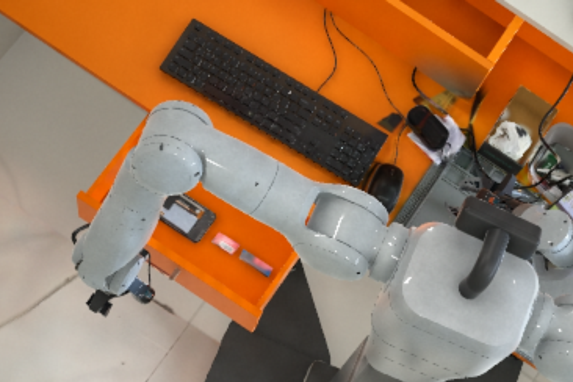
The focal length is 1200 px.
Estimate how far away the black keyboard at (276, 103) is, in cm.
231.7
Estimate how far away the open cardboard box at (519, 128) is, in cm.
244.4
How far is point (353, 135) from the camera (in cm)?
232.7
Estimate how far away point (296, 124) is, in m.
2.314
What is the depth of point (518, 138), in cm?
234.9
